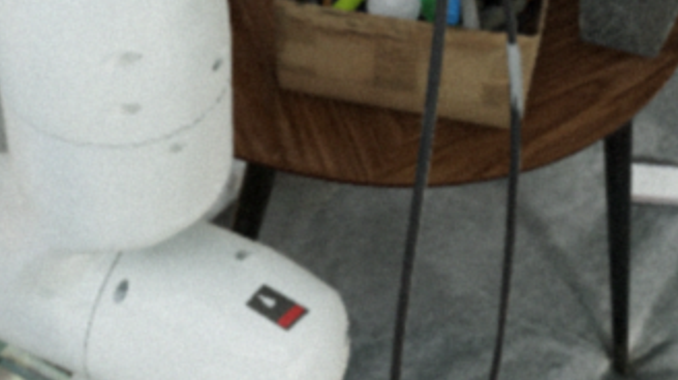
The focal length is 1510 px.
### Give me the range from the camera to the grey mesh basket at pixel (631,34). Answer in m. Answer in a sentence.
From the viewpoint of this photo, the grey mesh basket at pixel (631,34) is 1.3 meters away.

### Which of pixel (614,366) or pixel (25,217) is the shorter distance from the camera? Answer in a sentence.
Of the two, pixel (614,366) and pixel (25,217), the one nearest the camera is pixel (25,217).

### I'm wondering how far the grey mesh basket at pixel (631,34) is from pixel (439,195). Answer in m. Answer in a sentence.
From pixel (439,195) to the grey mesh basket at pixel (631,34) it is 0.5 meters.

### Distance from camera: which is greater, pixel (40,368) or pixel (439,195)? Answer in a sentence.
Of pixel (40,368) and pixel (439,195), the more remote from the camera is pixel (439,195).

### So how far away from us is pixel (302,352) in this picture in m? Tell me briefly.
The z-distance from the camera to pixel (302,352) is 0.8 meters.

### What is the distance between pixel (623,155) and pixel (25,217), measured point to point in m? Answer in a sentence.
In the real scene, pixel (623,155) and pixel (25,217) are separated by 0.8 meters, point to point.

### What distance separates pixel (623,155) from the camera in m? Answer in a sentence.
From the viewpoint of this photo, pixel (623,155) is 1.4 meters away.

### How far does pixel (672,50) lie from the point of view of this shot in m? Tell me briefly.
In camera coordinates, pixel (672,50) has a depth of 1.3 meters.

